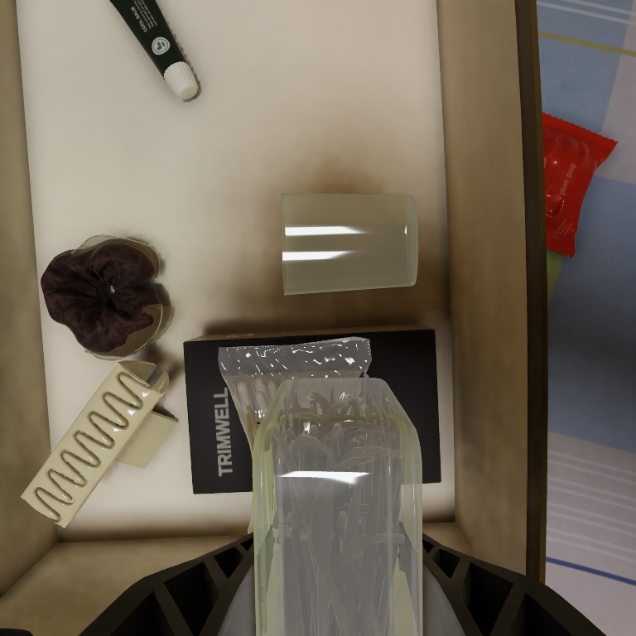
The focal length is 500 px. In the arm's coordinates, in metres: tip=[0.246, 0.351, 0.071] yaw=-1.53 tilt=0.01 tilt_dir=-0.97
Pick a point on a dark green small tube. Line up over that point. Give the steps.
Dark green small tube: pixel (151, 28)
Spot straight below the gripper: (335, 532)
Gap right in the picture ≈ -0.093 m
Gap up in the picture ≈ 0.206 m
Picture right, in the arm's axes = (cos(yaw), sin(yaw)) = (cos(-1.53), sin(-1.53)) = (0.041, -0.999)
Picture up, in the arm's axes = (-sin(yaw), cos(yaw)) = (0.999, 0.041)
Move = gap right * picture right + gap up * picture up = -0.093 * (0.041, -0.999) + 0.206 * (0.999, 0.041) = (0.202, 0.101) m
New position = tip + move = (0.246, 0.351) + (0.202, 0.101) = (0.448, 0.452) m
Distance to move = sqrt(0.202^2 + 0.101^2) = 0.226 m
Lined up to begin with (within 0.02 m)? 0.226 >= 0.02, so no
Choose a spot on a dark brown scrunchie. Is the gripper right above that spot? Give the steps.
Dark brown scrunchie: pixel (126, 336)
Spot straight below the gripper: (335, 532)
Gap right in the picture ≈ -0.104 m
Gap up in the picture ≈ 0.040 m
Picture right, in the arm's axes = (cos(yaw), sin(yaw)) = (cos(-1.53), sin(-1.53)) = (0.041, -0.999)
Picture up, in the arm's axes = (-sin(yaw), cos(yaw)) = (0.999, 0.041)
Move = gap right * picture right + gap up * picture up = -0.104 * (0.041, -0.999) + 0.040 * (0.999, 0.041) = (0.036, 0.106) m
New position = tip + move = (0.246, 0.351) + (0.036, 0.106) = (0.282, 0.457) m
Distance to move = sqrt(0.036^2 + 0.106^2) = 0.112 m
Lined up (within 0.02 m)? 0.112 >= 0.02, so no
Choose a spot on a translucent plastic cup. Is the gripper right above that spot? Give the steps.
Translucent plastic cup: pixel (358, 239)
Spot straight below the gripper: (335, 532)
Gap right in the picture ≈ 0.017 m
Gap up in the picture ≈ 0.087 m
Picture right, in the arm's axes = (cos(yaw), sin(yaw)) = (cos(-1.53), sin(-1.53)) = (0.041, -0.999)
Picture up, in the arm's axes = (-sin(yaw), cos(yaw)) = (0.999, 0.041)
Move = gap right * picture right + gap up * picture up = 0.017 * (0.041, -0.999) + 0.087 * (0.999, 0.041) = (0.088, -0.013) m
New position = tip + move = (0.246, 0.351) + (0.088, -0.013) = (0.334, 0.338) m
Distance to move = sqrt(0.088^2 + (-0.013)^2) = 0.089 m
Lined up (within 0.02 m)? 0.089 >= 0.02, so no
